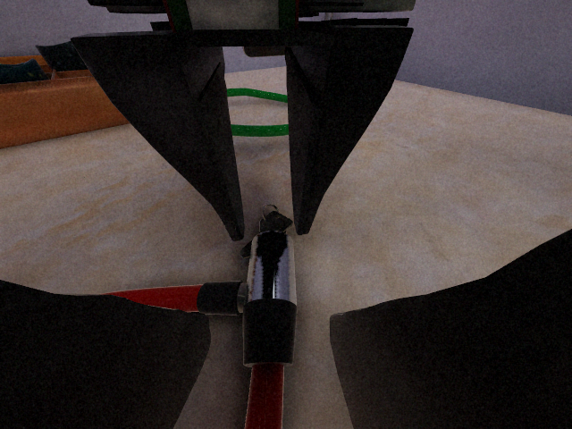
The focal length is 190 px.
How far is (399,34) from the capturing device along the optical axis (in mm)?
49

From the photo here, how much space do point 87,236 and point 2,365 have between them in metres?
0.156

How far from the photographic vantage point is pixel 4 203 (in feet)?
0.502

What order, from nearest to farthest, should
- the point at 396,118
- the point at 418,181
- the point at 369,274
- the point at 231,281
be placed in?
the point at 231,281 < the point at 369,274 < the point at 418,181 < the point at 396,118

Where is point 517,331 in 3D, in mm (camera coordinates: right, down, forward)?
(18, 9, 15)

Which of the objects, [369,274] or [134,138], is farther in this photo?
[134,138]

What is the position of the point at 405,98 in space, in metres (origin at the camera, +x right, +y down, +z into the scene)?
(0.241, -0.234, 0.383)

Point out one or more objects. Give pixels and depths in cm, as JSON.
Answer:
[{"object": "keys", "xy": [267, 222], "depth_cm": 12.3}, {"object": "red cable lock", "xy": [266, 314], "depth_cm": 7.6}]

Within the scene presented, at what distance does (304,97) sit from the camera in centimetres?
7.0

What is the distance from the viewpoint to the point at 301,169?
8.2cm

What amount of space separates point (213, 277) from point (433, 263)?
0.452 feet

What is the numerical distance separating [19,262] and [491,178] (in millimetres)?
383

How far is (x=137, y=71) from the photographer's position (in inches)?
1.88

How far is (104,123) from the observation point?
9.94 inches

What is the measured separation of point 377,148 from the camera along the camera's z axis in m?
0.229

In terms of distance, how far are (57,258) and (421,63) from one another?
762 mm

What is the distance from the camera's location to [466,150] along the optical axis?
23.0cm

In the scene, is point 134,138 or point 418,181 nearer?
point 418,181
